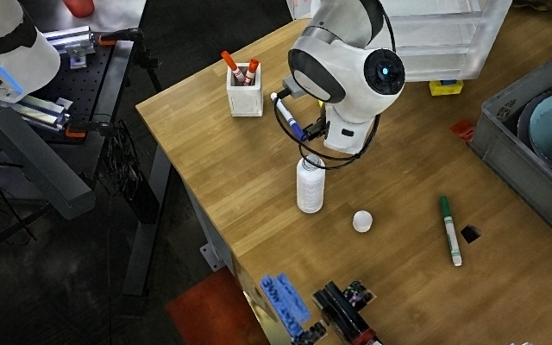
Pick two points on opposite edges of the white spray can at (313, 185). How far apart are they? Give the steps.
Physical span ≈ 4.9 cm
Endpoints: (296, 185), (324, 185)
Span in pixels = 324 − 296 = 28 px
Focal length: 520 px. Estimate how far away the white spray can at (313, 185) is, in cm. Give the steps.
Depth = focal length × physical span / span in pixels = 520 × 4.9 / 28 = 91.0 cm
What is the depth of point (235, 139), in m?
1.11
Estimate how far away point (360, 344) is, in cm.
85.0
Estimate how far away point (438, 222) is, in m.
1.00
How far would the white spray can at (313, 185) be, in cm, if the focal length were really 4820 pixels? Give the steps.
Depth = focal length × physical span / span in pixels = 4820 × 4.9 / 28 = 843.5 cm
